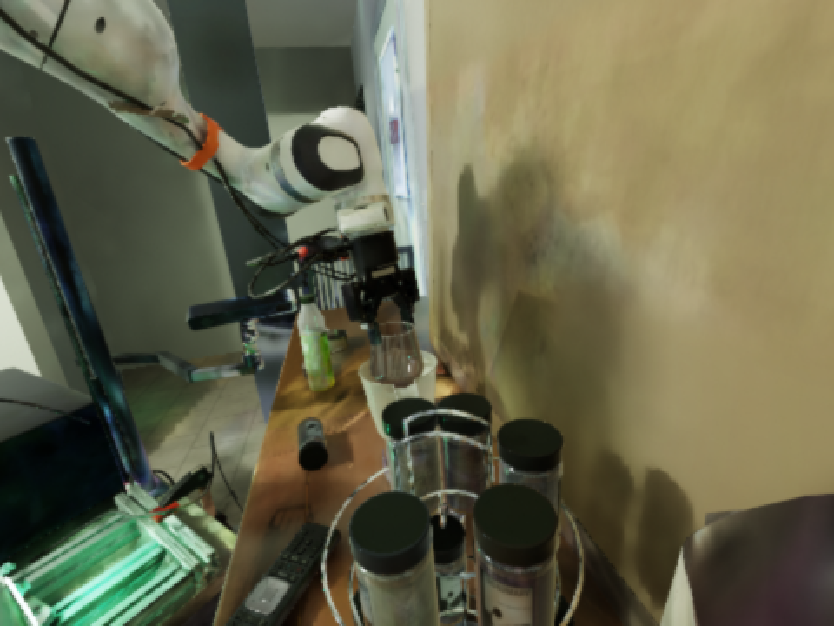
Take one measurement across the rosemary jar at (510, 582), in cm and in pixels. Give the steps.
True size ≈ 4.2 cm
Opposite edges: (476, 582), (555, 582)
Size in the image = 555 − 476 = 79 px
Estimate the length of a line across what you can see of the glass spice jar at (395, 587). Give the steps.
True size ≈ 4.1 cm
Opposite edges: (360, 591), (435, 584)
Size in the image = √((435 − 360)² + (591 − 584)²) = 75 px
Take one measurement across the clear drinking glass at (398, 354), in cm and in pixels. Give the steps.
True size ≈ 8.4 cm
Opposite edges: (370, 354), (422, 354)
Size in the image = 422 − 370 = 52 px
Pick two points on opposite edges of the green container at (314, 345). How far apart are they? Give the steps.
True size ≈ 21.5 cm
Opposite edges: (306, 293), (322, 391)
Size in the image = √((322 − 306)² + (391 − 293)²) = 99 px
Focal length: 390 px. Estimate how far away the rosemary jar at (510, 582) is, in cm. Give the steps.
Depth = focal length × true size ÷ size in the image = 390 × 4.2 ÷ 79 = 20.7 cm
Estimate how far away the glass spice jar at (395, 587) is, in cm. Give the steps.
Depth = focal length × true size ÷ size in the image = 390 × 4.1 ÷ 75 = 21.3 cm
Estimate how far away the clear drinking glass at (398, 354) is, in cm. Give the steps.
Depth = focal length × true size ÷ size in the image = 390 × 8.4 ÷ 52 = 63.0 cm
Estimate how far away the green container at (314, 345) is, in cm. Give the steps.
Depth = focal length × true size ÷ size in the image = 390 × 21.5 ÷ 99 = 84.7 cm
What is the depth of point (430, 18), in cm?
82.4
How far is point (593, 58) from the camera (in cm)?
34.5
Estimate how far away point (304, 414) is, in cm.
77.7
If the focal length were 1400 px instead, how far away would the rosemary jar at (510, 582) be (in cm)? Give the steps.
Depth = focal length × true size ÷ size in the image = 1400 × 4.2 ÷ 79 = 74.4 cm
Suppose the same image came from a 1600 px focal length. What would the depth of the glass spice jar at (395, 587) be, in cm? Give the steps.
Depth = focal length × true size ÷ size in the image = 1600 × 4.1 ÷ 75 = 87.5 cm
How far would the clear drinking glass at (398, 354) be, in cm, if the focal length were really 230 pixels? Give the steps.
Depth = focal length × true size ÷ size in the image = 230 × 8.4 ÷ 52 = 37.2 cm
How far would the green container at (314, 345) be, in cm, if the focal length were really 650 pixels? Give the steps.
Depth = focal length × true size ÷ size in the image = 650 × 21.5 ÷ 99 = 141.2 cm
